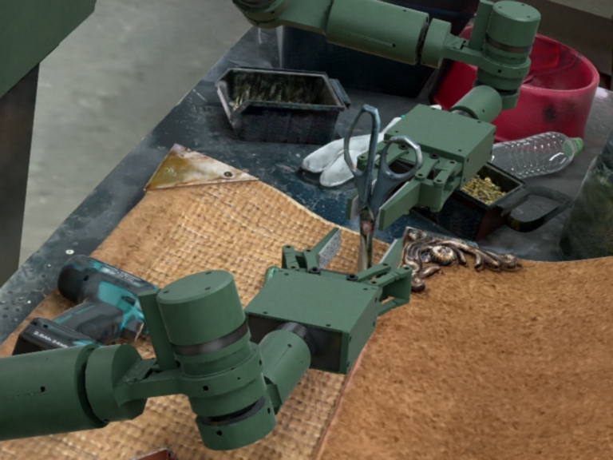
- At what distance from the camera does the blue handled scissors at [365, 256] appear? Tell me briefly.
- I'd say 1.16 m.
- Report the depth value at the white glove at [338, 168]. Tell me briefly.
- It's 1.66 m away.
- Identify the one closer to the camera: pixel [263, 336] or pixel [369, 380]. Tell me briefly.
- Pixel [263, 336], I think.
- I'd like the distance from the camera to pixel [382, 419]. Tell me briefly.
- About 1.19 m.
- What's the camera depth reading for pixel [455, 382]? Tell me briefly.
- I'd say 1.26 m.
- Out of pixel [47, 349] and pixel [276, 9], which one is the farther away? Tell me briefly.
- It's pixel [276, 9].
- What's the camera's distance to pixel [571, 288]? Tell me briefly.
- Roughly 1.40 m from the viewpoint.
